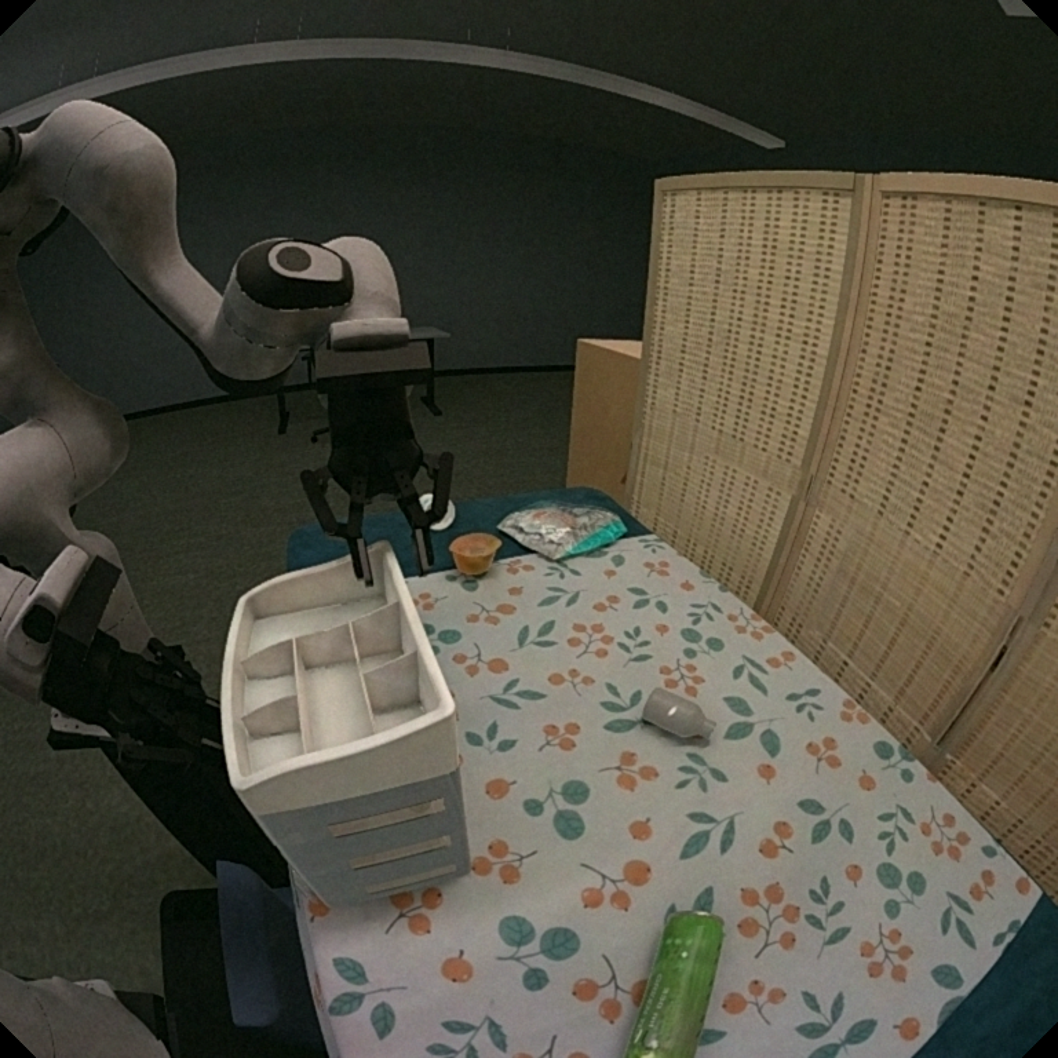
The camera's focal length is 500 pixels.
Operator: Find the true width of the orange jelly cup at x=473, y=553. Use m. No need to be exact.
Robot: About 0.07 m.
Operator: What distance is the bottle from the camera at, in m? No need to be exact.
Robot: The depth is 0.53 m.
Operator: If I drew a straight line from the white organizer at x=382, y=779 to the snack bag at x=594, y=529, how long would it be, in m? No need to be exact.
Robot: Approximately 0.74 m.
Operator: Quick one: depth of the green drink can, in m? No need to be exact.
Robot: Close to 0.24 m.
